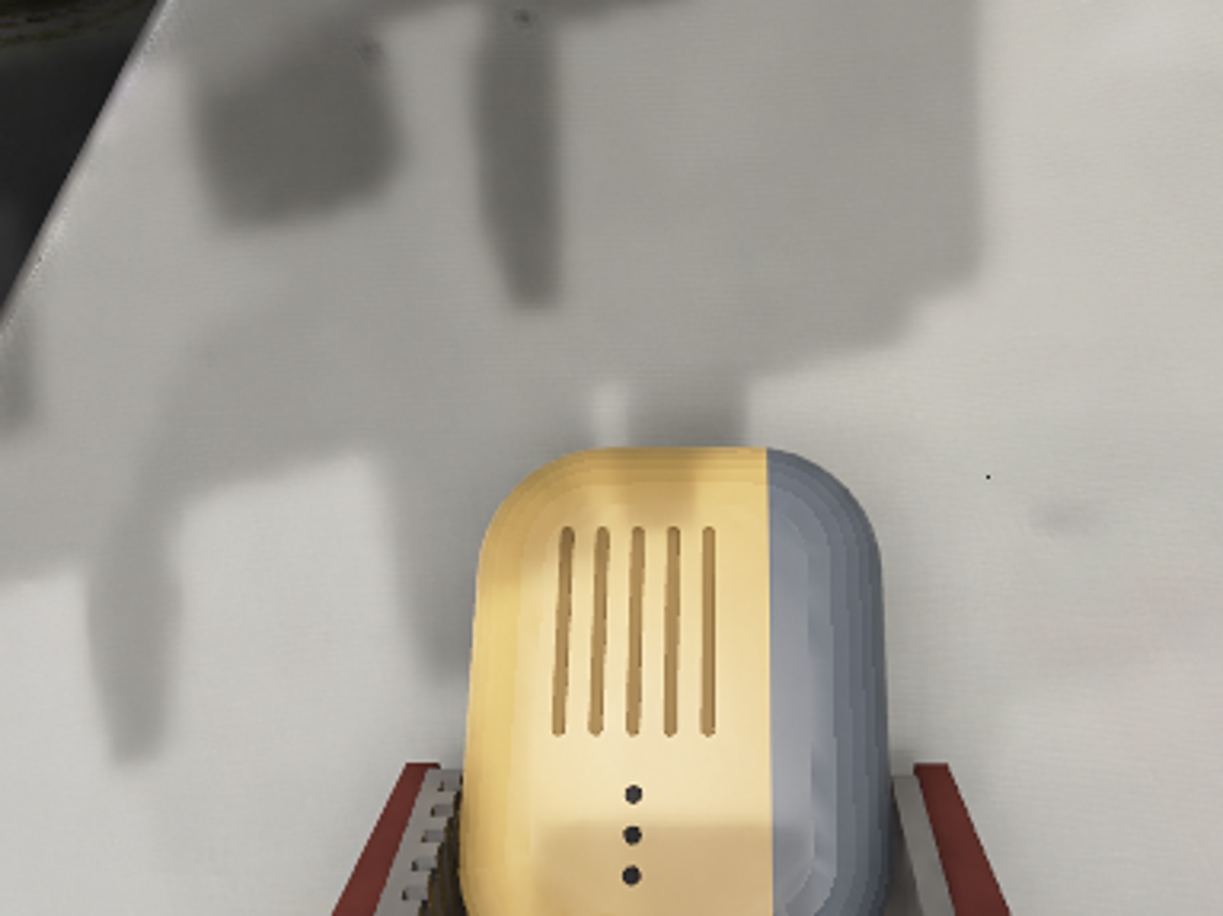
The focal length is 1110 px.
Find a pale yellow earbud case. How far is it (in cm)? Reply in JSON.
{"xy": [605, 767], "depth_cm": 11.8}
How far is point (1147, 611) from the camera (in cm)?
15.6
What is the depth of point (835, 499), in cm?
12.7
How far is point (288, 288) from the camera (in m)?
0.171
